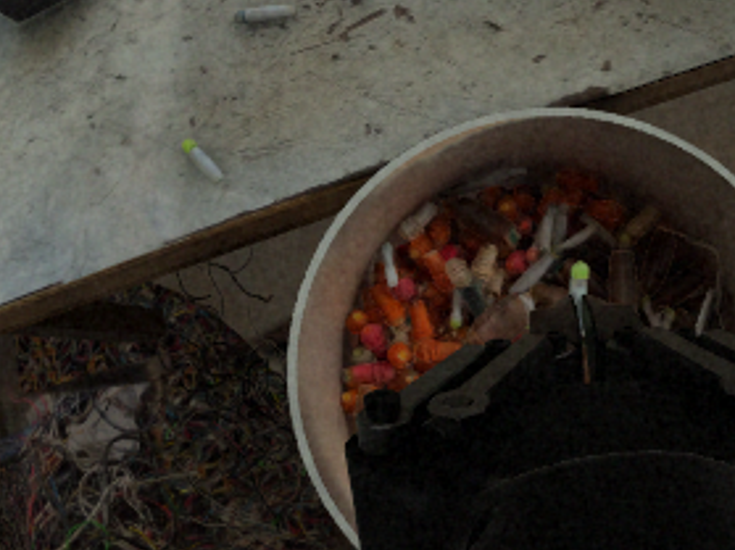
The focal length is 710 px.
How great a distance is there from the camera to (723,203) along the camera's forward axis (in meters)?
0.241

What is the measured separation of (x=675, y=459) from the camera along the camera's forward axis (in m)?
0.084

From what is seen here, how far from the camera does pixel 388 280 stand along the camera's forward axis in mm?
298

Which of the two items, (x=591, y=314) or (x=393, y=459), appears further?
(x=591, y=314)

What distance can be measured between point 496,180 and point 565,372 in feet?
0.510

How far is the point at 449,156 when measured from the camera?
26.1cm

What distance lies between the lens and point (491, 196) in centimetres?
30.3

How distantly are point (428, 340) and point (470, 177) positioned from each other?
0.236 ft

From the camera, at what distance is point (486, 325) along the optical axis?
284mm

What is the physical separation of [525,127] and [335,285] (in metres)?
0.093

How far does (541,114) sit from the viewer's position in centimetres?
23.9

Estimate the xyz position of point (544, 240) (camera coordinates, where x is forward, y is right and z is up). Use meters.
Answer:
(0.290, 0.074, 0.014)

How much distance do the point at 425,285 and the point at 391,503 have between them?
196 millimetres

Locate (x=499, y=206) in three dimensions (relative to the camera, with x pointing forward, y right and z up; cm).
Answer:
(30.0, 5.7, 2.9)

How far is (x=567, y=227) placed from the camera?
307mm

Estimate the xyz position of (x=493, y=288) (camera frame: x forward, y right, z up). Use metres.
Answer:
(0.296, 0.053, -0.006)

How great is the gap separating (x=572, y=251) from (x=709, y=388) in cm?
18.8

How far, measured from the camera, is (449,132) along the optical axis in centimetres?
24.2

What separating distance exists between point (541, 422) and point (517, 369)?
0.048 feet
